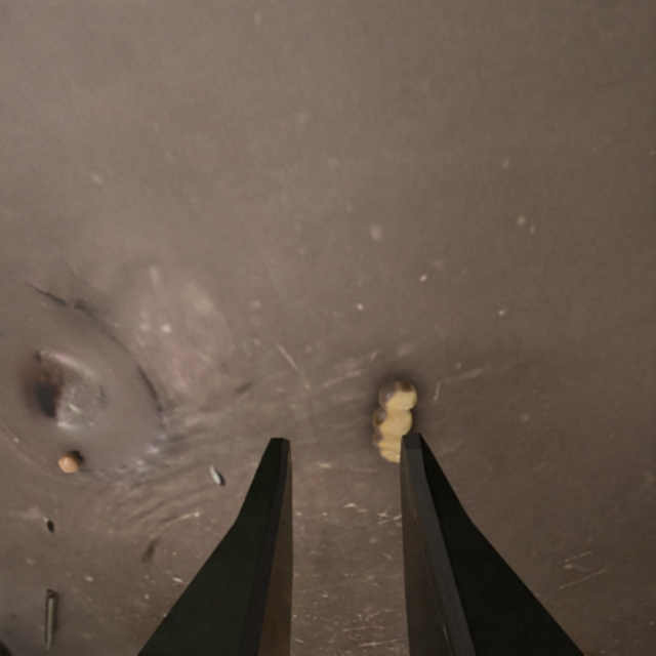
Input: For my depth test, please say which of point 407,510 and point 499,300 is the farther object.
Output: point 499,300
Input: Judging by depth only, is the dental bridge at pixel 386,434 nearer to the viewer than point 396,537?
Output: yes
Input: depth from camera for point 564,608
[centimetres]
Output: 25.5
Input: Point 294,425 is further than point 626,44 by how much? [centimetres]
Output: 6.4
